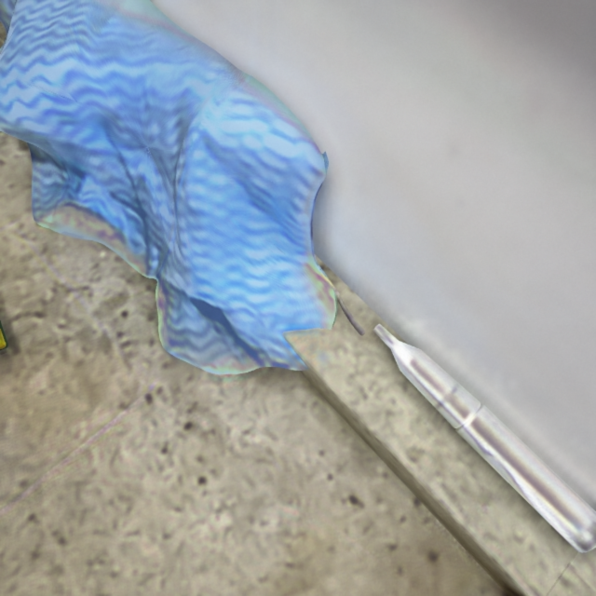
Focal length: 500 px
Let me know the depth of the slim silvery cylinder @ (570, 515). Answer in a sentence.
Answer: The z-distance from the camera to the slim silvery cylinder @ (570, 515) is 18.3 cm.
Tell me the distance between the spot at (229, 347) and the slim silvery cylinder @ (570, 515). Answer in a sentence.
Answer: As the crow flies, the spot at (229, 347) to the slim silvery cylinder @ (570, 515) is 14.9 cm.
Say the depth of the spot at (344, 501). Answer in a sentence.
Answer: Looking through the camera, the spot at (344, 501) is about 21.3 cm away.
Compute the depth of the spot at (229, 347) in camera coordinates. Answer in a sentence.
Answer: The spot at (229, 347) sits 22.8 cm from the camera.
